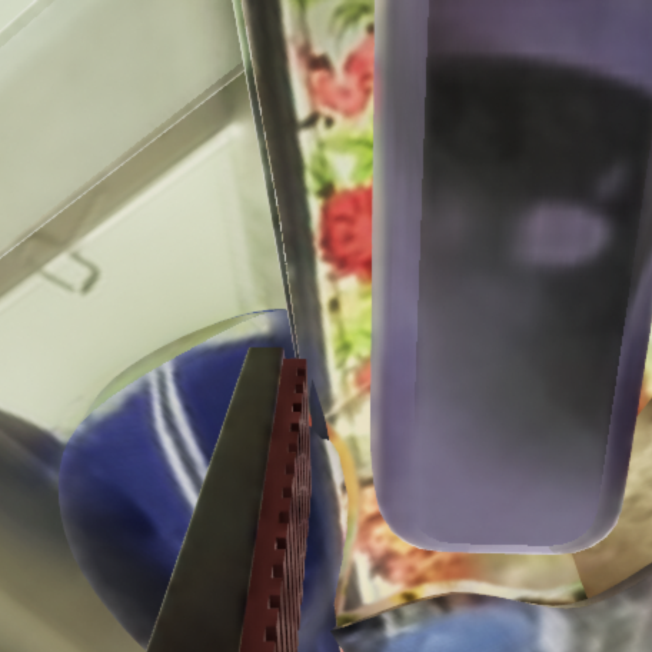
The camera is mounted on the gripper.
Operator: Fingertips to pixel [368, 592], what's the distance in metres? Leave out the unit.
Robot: 0.056
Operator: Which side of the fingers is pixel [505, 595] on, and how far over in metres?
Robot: 0.008 right
